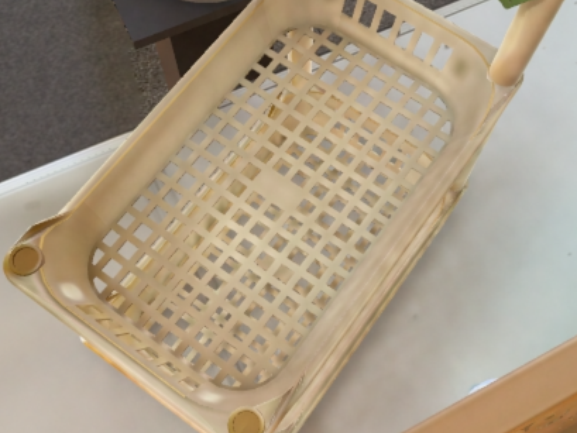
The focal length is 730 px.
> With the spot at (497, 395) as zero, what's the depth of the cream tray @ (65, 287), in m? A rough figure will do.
roughly 0.17 m
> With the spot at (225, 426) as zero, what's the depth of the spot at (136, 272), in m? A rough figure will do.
roughly 0.07 m
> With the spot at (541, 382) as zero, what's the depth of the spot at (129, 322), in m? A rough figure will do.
roughly 0.19 m
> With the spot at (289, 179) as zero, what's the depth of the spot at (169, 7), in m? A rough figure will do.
roughly 0.23 m
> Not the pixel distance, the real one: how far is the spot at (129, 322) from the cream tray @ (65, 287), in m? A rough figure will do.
roughly 0.04 m
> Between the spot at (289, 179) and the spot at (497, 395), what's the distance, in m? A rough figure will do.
roughly 0.25 m
